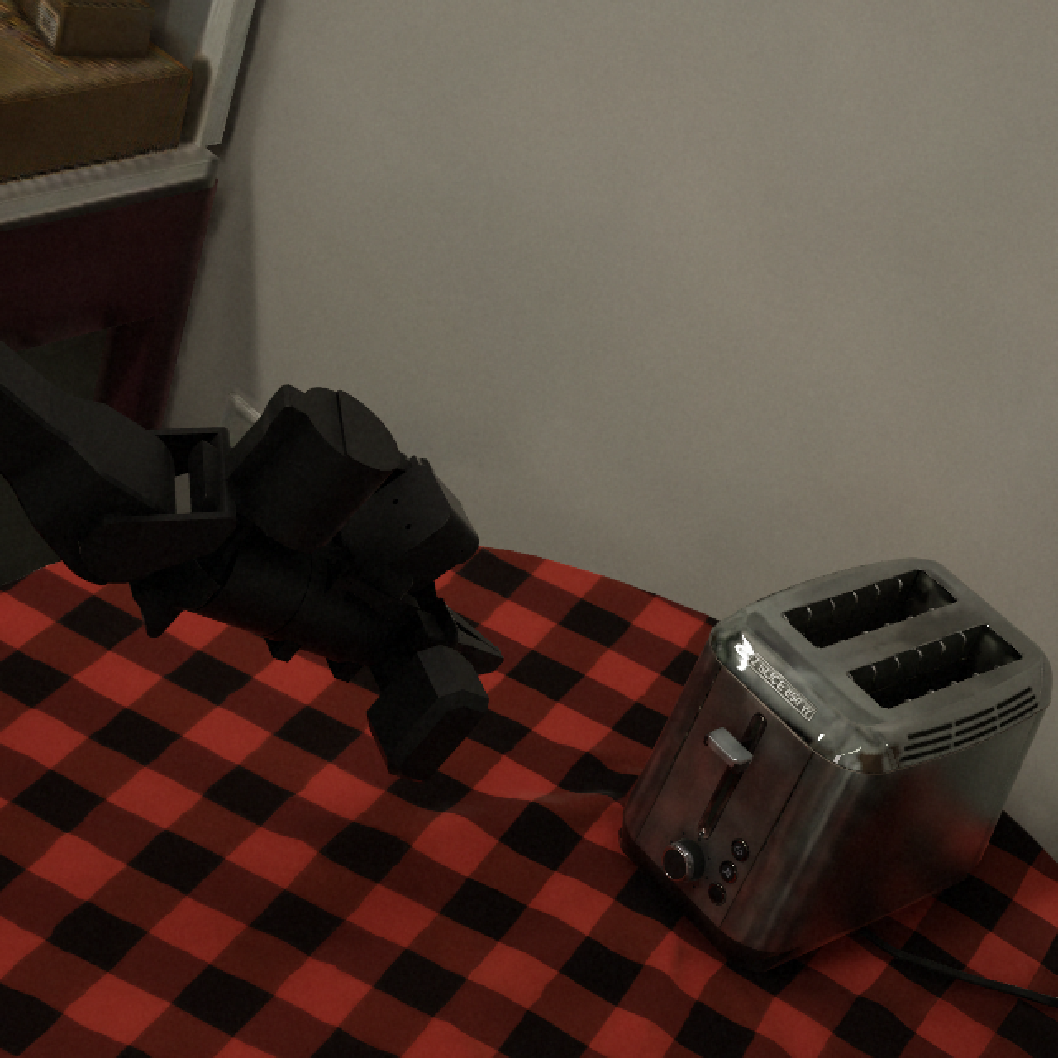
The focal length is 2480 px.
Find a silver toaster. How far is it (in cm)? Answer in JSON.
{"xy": [800, 776], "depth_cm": 145.6}
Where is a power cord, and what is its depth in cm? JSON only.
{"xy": [933, 964], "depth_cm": 157.2}
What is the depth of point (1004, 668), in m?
1.53
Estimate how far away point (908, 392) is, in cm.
178.7
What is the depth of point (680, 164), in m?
1.88
